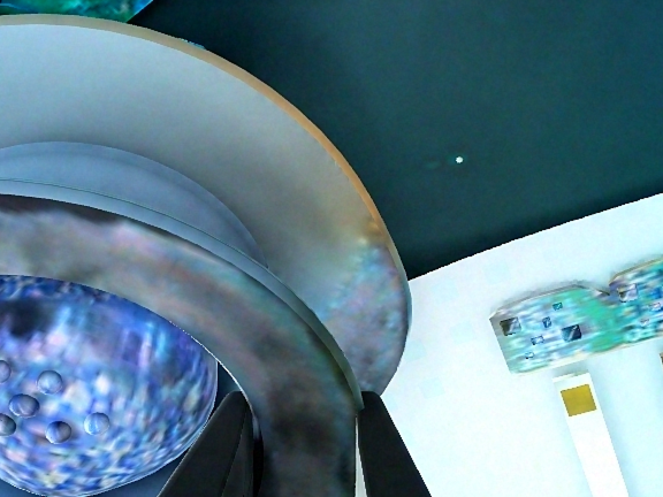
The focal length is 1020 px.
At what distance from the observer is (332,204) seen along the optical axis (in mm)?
160

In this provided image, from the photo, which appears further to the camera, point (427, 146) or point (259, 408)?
point (427, 146)

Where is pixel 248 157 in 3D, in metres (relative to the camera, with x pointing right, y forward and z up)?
(-0.013, 0.155, 0.014)

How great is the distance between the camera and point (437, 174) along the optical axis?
221 mm

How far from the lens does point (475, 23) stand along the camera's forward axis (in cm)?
20.0

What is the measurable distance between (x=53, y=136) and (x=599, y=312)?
0.14m

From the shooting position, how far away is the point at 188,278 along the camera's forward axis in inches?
4.91

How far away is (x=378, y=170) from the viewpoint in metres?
0.22

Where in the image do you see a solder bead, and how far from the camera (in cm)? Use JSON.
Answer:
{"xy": [30, 403], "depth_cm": 15.0}

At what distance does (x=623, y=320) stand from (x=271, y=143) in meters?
0.12

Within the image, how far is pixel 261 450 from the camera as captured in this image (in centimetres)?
14.5

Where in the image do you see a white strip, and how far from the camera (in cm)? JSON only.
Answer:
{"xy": [596, 443], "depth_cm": 26.2}

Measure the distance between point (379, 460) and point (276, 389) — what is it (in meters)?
0.02

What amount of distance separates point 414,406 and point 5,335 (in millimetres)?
133

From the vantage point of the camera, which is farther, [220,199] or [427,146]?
[427,146]

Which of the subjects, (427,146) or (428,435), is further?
(428,435)

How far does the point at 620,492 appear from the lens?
10.78 inches

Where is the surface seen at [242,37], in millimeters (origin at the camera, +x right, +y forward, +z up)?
(-18, 202, 42)

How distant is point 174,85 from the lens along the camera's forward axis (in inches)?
5.83
